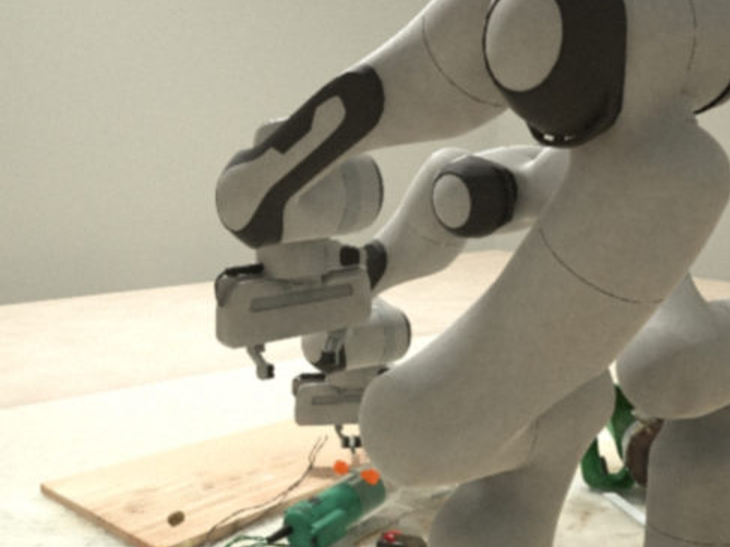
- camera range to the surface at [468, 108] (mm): 728
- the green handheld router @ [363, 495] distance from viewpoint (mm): 1306
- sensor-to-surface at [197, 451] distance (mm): 1600
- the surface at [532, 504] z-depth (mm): 762
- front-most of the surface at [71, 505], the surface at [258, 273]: surface at [258, 273]
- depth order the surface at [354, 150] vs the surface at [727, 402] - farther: surface at [727, 402]
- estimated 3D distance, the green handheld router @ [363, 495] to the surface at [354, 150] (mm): 689
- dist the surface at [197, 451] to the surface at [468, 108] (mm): 1064
